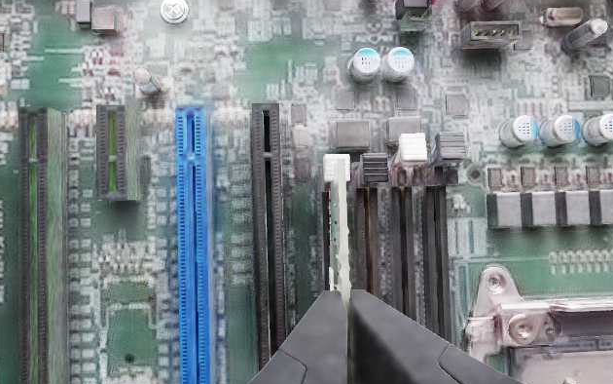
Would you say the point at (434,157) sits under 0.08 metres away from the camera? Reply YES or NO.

NO.

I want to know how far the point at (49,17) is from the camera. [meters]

0.134 metres from the camera.

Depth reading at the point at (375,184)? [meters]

Roughly 0.127 metres.

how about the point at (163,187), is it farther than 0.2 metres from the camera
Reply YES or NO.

NO.

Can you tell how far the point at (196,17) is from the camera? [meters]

0.137 metres.

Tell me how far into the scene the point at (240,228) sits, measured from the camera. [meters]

Approximately 0.136 metres.

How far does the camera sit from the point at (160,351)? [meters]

0.133 metres, roughly.

